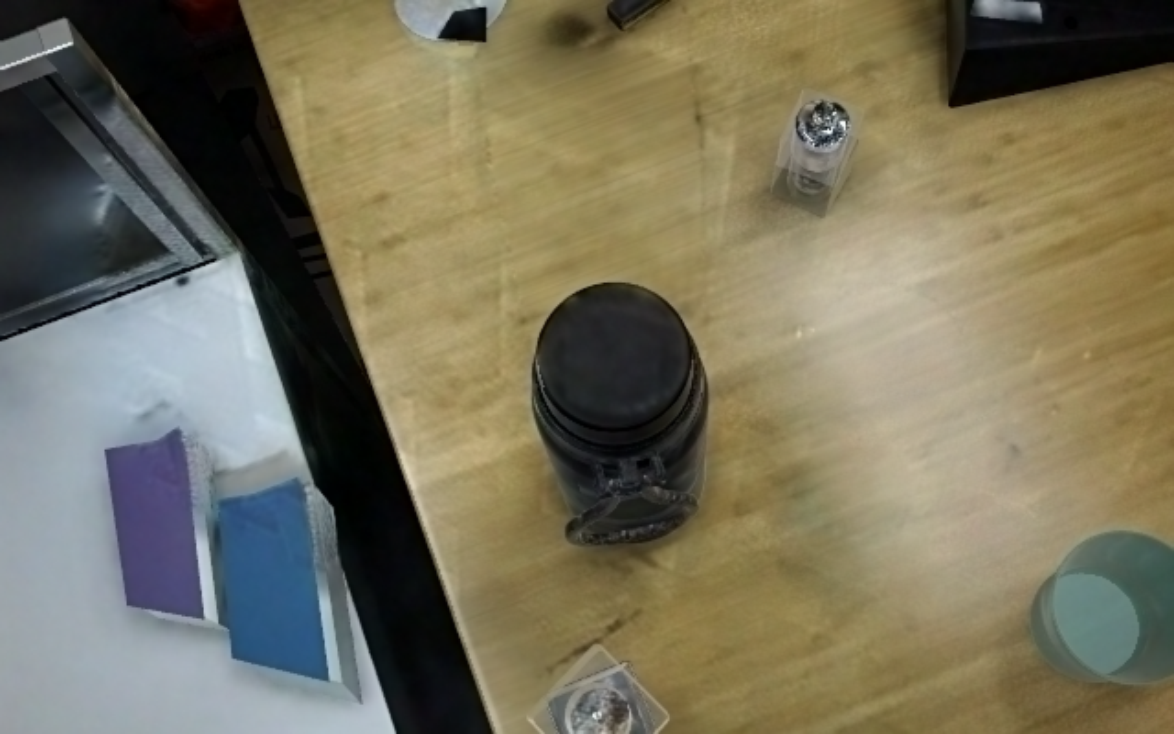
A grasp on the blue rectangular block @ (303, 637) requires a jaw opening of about 2.7 in.
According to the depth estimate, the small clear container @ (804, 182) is 32.4 in from the camera.
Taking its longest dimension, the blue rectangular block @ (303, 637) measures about 4.6 in.
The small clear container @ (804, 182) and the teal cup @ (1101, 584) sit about 11.0 in from each other.
